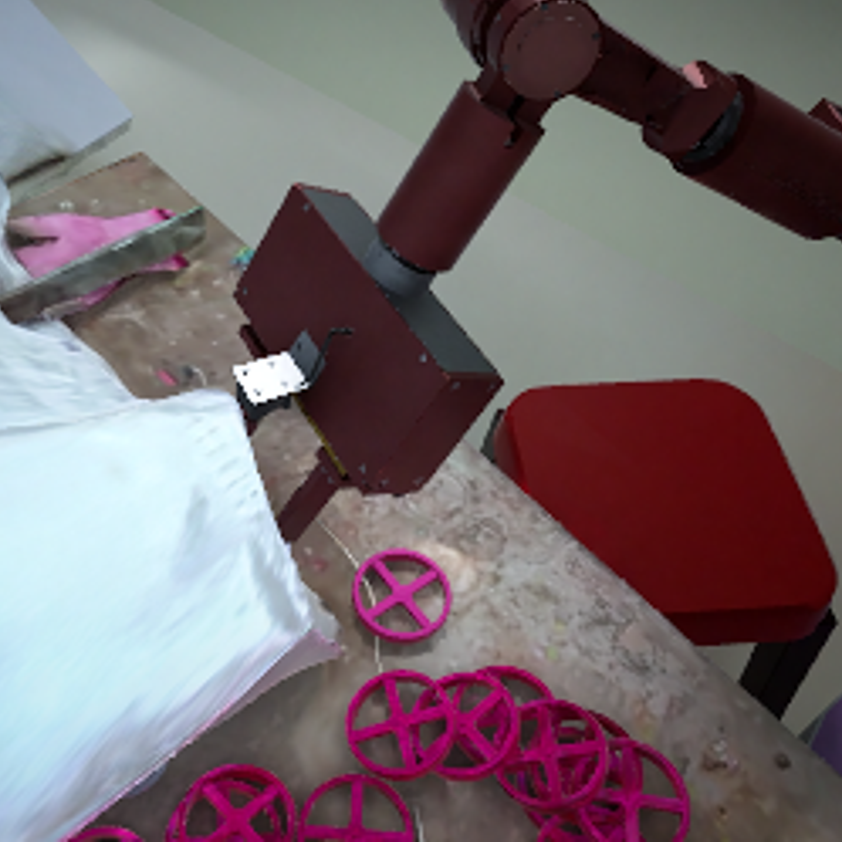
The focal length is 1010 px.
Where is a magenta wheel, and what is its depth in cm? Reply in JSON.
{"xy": [393, 677], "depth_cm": 61.0}
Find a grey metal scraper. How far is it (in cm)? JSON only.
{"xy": [69, 289], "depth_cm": 79.9}
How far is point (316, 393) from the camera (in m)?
0.543
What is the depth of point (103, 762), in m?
0.500
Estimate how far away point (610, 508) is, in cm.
100.4
